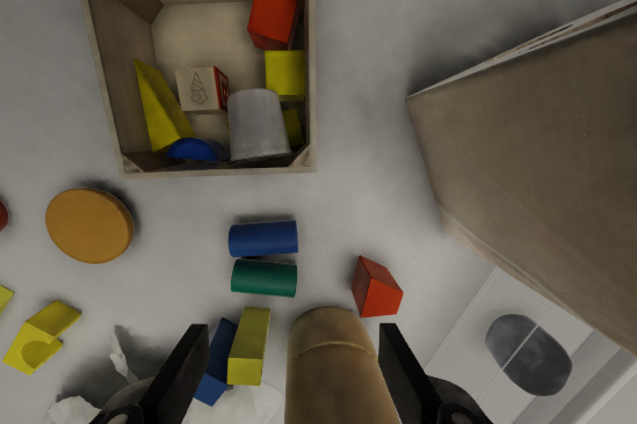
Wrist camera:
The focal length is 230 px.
How far does the hand have to reach forward to get level with the yellow arch block @ (37, 348)? roughly 4.2 inches
How far does the hand have to reach forward to get level with the spot at pixel (74, 199)? roughly 3.4 inches
How far does the hand have to reach forward to get level with the orange round disc? roughly 3.5 inches
